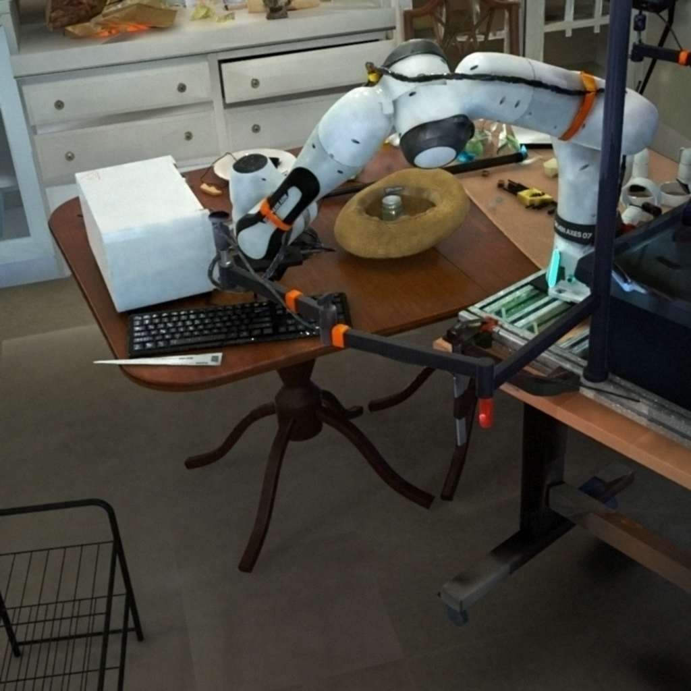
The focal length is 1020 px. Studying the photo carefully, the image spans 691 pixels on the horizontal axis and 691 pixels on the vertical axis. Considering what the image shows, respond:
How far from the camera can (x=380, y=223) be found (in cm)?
226.1

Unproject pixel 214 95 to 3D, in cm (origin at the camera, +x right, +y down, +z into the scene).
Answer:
(-48.9, -93.2, 380.6)

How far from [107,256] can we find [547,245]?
98.0 cm

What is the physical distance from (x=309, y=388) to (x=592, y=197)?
1.071m

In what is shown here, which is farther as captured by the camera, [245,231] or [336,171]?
[245,231]

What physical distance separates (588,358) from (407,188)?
0.874 meters

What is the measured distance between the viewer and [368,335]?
1479 millimetres

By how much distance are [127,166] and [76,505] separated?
0.771 metres

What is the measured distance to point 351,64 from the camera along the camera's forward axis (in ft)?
12.508

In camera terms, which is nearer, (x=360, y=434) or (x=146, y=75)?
(x=360, y=434)

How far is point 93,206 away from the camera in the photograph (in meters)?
2.153

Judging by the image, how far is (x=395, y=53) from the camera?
167.3 cm

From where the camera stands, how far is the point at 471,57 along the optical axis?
162.4 cm

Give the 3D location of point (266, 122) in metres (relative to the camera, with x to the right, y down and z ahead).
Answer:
(-0.303, -0.852, 3.898)

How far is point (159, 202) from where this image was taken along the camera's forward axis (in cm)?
215.5

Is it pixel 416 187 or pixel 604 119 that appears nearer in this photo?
pixel 604 119

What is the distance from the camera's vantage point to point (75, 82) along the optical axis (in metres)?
3.631

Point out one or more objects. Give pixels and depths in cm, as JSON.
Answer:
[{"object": "white toaster oven", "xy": [148, 228], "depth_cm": 207.4}, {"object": "white paper strip", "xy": [187, 359], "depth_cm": 199.6}, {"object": "black keyboard", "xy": [162, 325], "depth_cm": 208.1}, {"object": "long black bar", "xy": [487, 161], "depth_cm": 266.0}, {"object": "metal rack", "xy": [43, 507], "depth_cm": 218.2}, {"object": "chair", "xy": [426, 10], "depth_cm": 376.5}]
